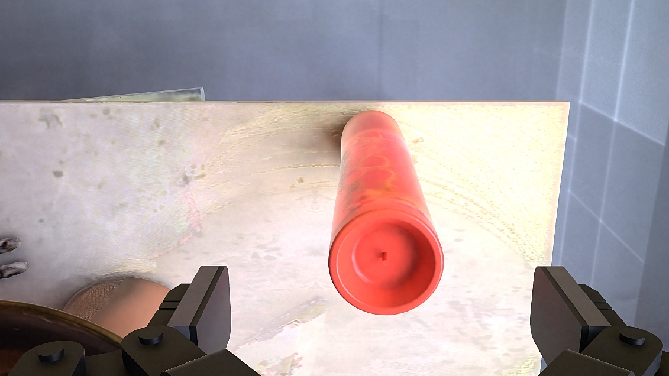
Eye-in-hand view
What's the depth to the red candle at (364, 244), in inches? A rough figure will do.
8 in

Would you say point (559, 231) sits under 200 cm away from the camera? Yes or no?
yes

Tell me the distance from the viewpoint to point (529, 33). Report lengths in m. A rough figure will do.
0.86 m

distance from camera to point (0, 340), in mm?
299 mm

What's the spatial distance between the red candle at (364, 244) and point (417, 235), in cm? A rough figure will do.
2 cm

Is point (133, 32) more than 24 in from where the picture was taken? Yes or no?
yes

